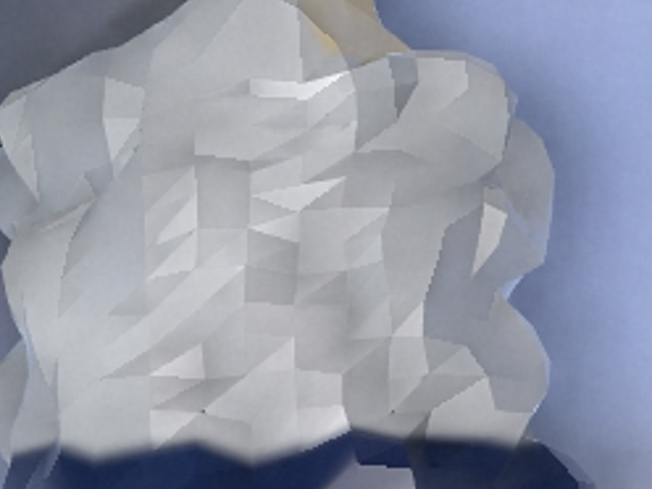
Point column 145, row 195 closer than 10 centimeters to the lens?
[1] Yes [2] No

[2] No

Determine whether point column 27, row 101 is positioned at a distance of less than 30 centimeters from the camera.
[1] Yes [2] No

[1] Yes

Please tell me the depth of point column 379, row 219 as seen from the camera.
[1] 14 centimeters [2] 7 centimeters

[1] 14 centimeters

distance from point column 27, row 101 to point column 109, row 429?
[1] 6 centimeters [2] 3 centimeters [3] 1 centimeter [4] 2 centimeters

[2] 3 centimeters

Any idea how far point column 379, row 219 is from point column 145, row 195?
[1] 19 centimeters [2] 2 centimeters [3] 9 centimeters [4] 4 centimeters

[2] 2 centimeters

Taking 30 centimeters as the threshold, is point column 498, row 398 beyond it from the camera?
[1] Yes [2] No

[2] No

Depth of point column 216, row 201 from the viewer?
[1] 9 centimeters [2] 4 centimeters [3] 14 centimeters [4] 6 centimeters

[3] 14 centimeters

